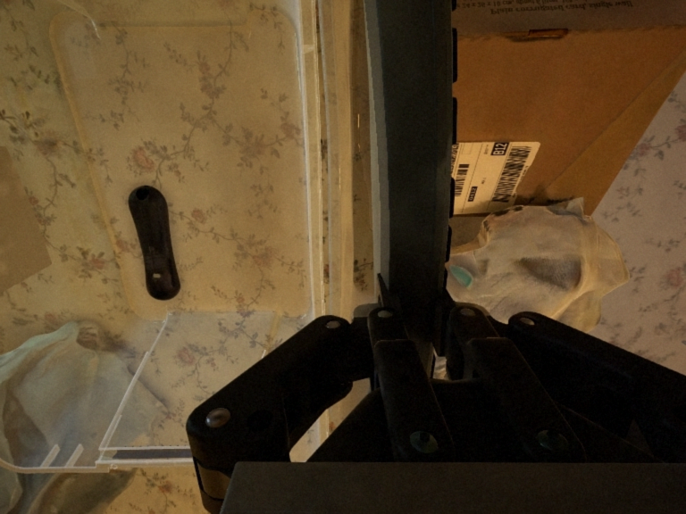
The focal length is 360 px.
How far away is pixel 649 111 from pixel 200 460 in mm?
471

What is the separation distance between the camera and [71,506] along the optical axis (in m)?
0.489

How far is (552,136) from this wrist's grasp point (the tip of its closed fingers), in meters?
0.313

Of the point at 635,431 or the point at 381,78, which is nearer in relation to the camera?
the point at 635,431

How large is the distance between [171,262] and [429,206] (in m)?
0.553

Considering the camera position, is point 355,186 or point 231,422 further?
point 355,186

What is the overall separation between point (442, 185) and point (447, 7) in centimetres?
5.0

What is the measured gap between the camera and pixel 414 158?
118mm

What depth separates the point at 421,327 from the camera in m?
0.147

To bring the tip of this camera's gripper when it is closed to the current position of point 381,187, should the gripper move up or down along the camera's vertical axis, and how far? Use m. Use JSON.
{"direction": "up", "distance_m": 0.044}

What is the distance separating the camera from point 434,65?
0.105 meters

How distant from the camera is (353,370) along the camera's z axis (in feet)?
0.394

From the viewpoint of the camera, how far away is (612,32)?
30.1 cm

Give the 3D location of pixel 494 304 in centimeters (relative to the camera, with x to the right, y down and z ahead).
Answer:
(16.2, 5.1, 38.0)

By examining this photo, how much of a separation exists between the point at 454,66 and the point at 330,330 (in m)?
0.092

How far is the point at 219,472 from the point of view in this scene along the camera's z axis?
3.10 inches

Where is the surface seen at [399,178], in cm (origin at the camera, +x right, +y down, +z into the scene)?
(2.0, -2.7, 12.3)

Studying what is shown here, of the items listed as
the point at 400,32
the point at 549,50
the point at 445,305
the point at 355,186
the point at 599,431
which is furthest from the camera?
the point at 355,186

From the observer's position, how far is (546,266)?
370 mm

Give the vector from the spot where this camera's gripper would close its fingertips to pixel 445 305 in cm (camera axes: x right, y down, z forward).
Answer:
(0.9, 0.2, -3.6)

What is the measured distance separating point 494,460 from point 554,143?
0.397m

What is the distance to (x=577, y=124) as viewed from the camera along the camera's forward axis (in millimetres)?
362

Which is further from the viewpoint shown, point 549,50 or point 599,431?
point 549,50

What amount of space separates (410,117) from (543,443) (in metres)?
0.094

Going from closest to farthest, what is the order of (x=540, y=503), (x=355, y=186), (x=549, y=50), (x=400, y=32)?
(x=540, y=503) < (x=400, y=32) < (x=549, y=50) < (x=355, y=186)

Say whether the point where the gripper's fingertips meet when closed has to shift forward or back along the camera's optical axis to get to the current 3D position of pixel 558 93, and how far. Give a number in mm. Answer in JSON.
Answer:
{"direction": "forward", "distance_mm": 171}

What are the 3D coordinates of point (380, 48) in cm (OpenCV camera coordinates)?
(1.1, -6.4, 10.9)
